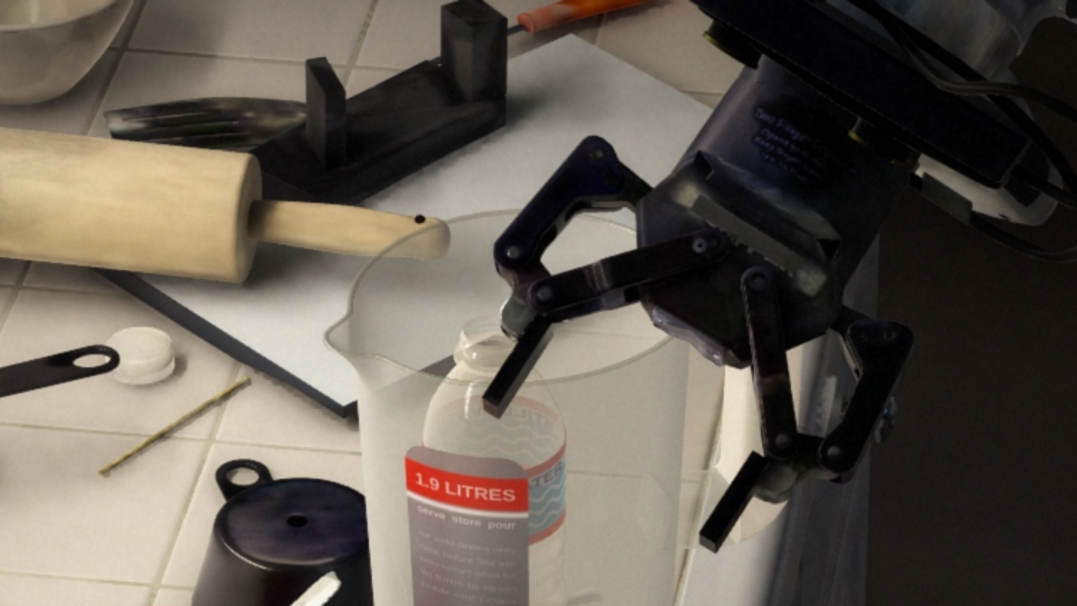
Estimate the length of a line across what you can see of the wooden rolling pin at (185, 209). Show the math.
Real size ≈ 5.7 cm
Edge pixels: (178, 275), (192, 147)
Size in the image = √((192 − 178)² + (275 − 147)²) = 129 px
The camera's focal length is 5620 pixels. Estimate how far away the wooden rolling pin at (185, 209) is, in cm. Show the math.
Depth = focal length × real size ÷ size in the image = 5620 × 5.7 ÷ 129 = 248.3 cm
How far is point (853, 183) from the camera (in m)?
2.01
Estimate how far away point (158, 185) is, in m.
2.49
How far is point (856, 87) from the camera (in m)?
1.94
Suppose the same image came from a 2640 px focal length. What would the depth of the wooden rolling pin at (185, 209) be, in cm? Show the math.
Depth = focal length × real size ÷ size in the image = 2640 × 5.7 ÷ 129 = 116.7 cm
